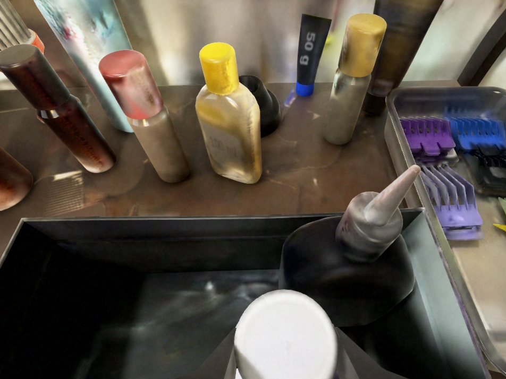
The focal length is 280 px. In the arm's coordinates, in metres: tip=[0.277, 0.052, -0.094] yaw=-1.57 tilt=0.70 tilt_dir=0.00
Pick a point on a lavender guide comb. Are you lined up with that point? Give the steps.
Lavender guide comb: pixel (459, 215)
Spot straight below the gripper: (284, 331)
Gap right in the picture ≈ 0.148 m
Gap up in the picture ≈ 0.097 m
Picture right, in the arm's axes = (cos(yaw), sin(yaw)) = (cos(-1.57), sin(-1.57)) = (0.001, -1.000)
Picture up, in the arm's axes = (-sin(yaw), cos(yaw)) = (1.000, 0.001)
Move = gap right × picture right + gap up × picture up = 0.148 × (0.001, -1.000) + 0.097 × (1.000, 0.001) = (0.097, -0.148) m
Target = tip + move = (0.277, 0.052) + (0.097, -0.148) = (0.374, -0.096) m
Distance to move = √(0.097² + (-0.148)²) = 0.177 m
Lined up (within 0.02 m)? 0.177 ≥ 0.02, so no
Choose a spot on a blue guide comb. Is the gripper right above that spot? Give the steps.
Blue guide comb: pixel (490, 126)
Spot straight below the gripper: (284, 331)
Gap right in the picture ≈ 0.220 m
Gap up in the picture ≈ 0.205 m
Picture right, in the arm's axes = (cos(yaw), sin(yaw)) = (cos(-1.57), sin(-1.57)) = (0.001, -1.000)
Picture up, in the arm's axes = (-sin(yaw), cos(yaw)) = (1.000, 0.001)
Move = gap right × picture right + gap up × picture up = 0.220 × (0.001, -1.000) + 0.205 × (1.000, 0.001) = (0.205, -0.220) m
Target = tip + move = (0.277, 0.052) + (0.205, -0.220) = (0.482, -0.168) m
Distance to move = √(0.205² + (-0.220)²) = 0.301 m
Lined up (within 0.02 m)? 0.301 ≥ 0.02, so no
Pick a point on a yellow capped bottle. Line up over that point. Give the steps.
Yellow capped bottle: pixel (238, 158)
Spot straight below the gripper: (284, 331)
Gap right in the picture ≈ -0.035 m
Gap up in the picture ≈ 0.149 m
Picture right, in the arm's axes = (cos(yaw), sin(yaw)) = (cos(-1.57), sin(-1.57)) = (0.001, -1.000)
Picture up, in the arm's axes = (-sin(yaw), cos(yaw)) = (1.000, 0.001)
Move = gap right × picture right + gap up × picture up = -0.035 × (0.001, -1.000) + 0.149 × (1.000, 0.001) = (0.149, 0.035) m
Target = tip + move = (0.277, 0.052) + (0.149, 0.035) = (0.426, 0.087) m
Distance to move = √(0.149² + 0.035²) = 0.153 m
Lined up to begin with (within 0.02 m)? 0.153 ≥ 0.02, so no
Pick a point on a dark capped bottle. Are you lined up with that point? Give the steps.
Dark capped bottle: pixel (71, 131)
Spot straight below the gripper: (284, 331)
Gap right in the picture ≈ -0.178 m
Gap up in the picture ≈ 0.163 m
Picture right, in the arm's axes = (cos(yaw), sin(yaw)) = (cos(-1.57), sin(-1.57)) = (0.001, -1.000)
Picture up, in the arm's axes = (-sin(yaw), cos(yaw)) = (1.000, 0.001)
Move = gap right × picture right + gap up × picture up = -0.178 × (0.001, -1.000) + 0.163 × (1.000, 0.001) = (0.163, 0.178) m
Target = tip + move = (0.277, 0.052) + (0.163, 0.178) = (0.440, 0.230) m
Distance to move = √(0.163² + 0.178²) = 0.241 m
Lined up (within 0.02 m)? 0.241 ≥ 0.02, so no
